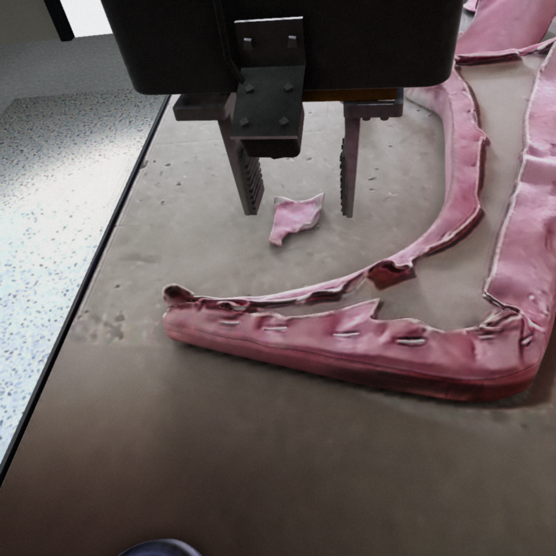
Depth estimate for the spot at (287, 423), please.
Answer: Approximately 199 millimetres.
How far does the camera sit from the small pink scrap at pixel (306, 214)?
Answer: Approximately 285 millimetres.
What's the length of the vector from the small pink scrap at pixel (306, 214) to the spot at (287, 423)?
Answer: Approximately 132 millimetres.
